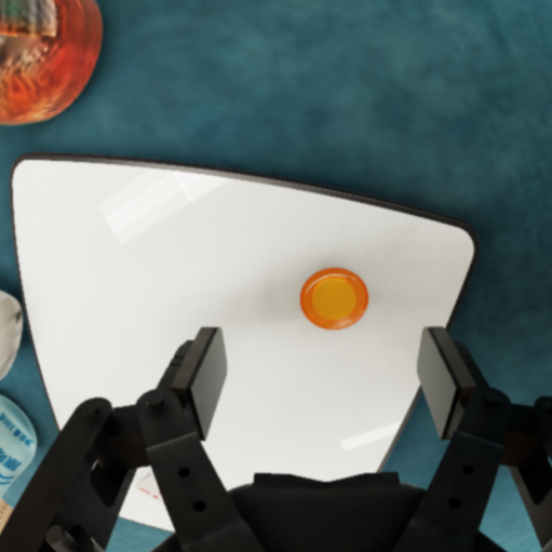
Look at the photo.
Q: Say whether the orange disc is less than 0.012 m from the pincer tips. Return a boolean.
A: False
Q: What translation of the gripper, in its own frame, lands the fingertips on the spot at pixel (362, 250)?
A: 0.017 m to the right, 0.027 m up, 0.030 m forward
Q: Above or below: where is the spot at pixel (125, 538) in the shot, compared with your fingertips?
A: Below
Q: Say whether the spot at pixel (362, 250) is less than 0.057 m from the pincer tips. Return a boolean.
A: True
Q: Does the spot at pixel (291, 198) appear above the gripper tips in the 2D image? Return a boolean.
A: True
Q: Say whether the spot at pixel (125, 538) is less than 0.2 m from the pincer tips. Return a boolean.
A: False
